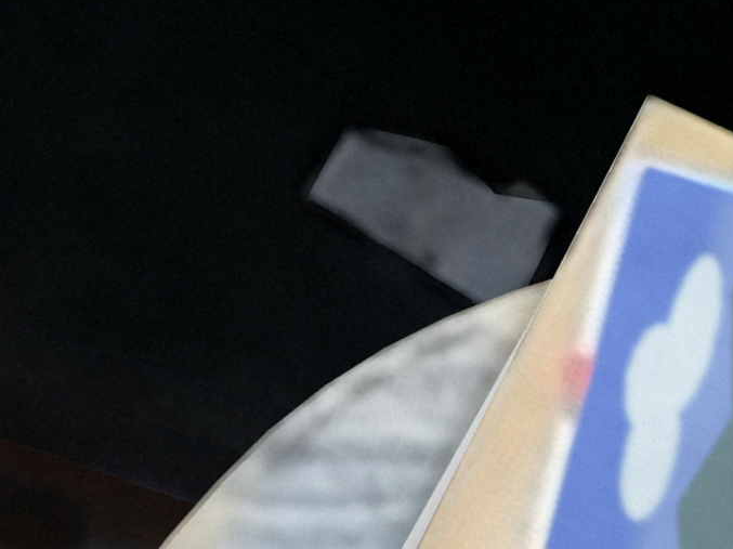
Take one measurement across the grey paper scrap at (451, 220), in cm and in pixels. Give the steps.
Real size ≈ 8.2 cm
Endpoints: (327, 159), (538, 263)
Size in the image = √((538 − 327)² + (263 − 159)²) = 235 px
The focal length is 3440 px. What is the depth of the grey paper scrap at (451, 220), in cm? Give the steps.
Distance from the camera = focal length × real size ÷ size in the image = 3440 × 8.2 ÷ 235 = 120.0 cm
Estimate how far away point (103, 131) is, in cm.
118.3
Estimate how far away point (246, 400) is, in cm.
111.9
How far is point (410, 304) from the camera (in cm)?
116.8
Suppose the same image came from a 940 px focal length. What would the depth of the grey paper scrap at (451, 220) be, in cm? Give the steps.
Distance from the camera = focal length × real size ÷ size in the image = 940 × 8.2 ÷ 235 = 32.8 cm
